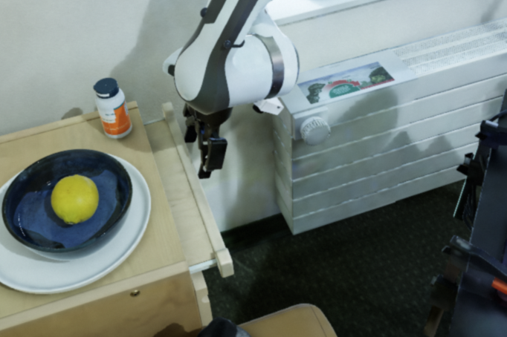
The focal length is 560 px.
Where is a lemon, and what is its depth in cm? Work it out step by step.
Location: (78, 191)
Opposite edges: (69, 175), (80, 222)
Apparent span = sqrt((80 - 69)^2 + (222 - 175)^2) = 48 px
Real span: about 7.1 cm
Depth = focal length * real span / apparent span = 560 * 7.1 / 48 = 82.8 cm
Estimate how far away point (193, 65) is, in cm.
71.6
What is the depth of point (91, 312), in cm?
78.7
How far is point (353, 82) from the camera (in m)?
1.247
